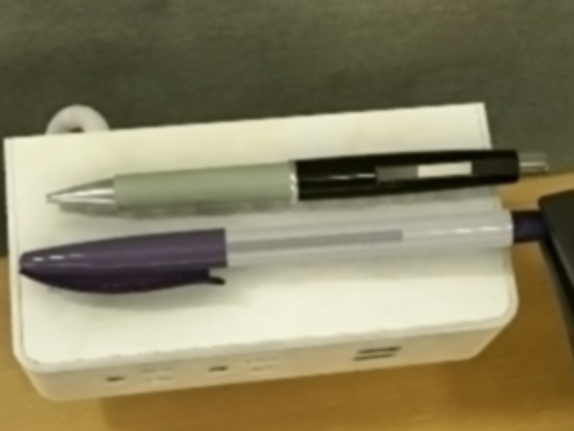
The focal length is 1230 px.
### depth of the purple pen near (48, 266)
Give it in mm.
Close to 326 millimetres.

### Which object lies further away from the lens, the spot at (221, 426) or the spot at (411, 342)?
The spot at (221, 426) is further away.

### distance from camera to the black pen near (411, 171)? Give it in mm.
The camera is 341 millimetres from the black pen near (411, 171).

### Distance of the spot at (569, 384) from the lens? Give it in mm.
Estimated at 423 millimetres.

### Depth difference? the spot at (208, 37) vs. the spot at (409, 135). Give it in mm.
Approximately 137 millimetres.

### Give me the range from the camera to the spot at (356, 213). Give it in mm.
Estimated at 352 millimetres.

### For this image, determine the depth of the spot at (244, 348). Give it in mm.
338 millimetres.

